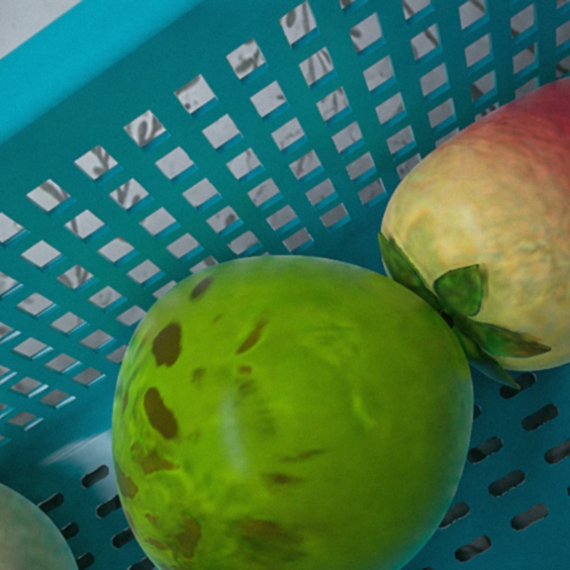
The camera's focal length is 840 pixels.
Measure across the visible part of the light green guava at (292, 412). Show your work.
Physical span ≈ 7.0 cm
Edge pixels: (113, 412), (473, 412)
Span in the image = 473 - 113 = 360 px
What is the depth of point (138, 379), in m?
0.16
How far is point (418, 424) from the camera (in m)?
0.15
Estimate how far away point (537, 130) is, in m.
0.17
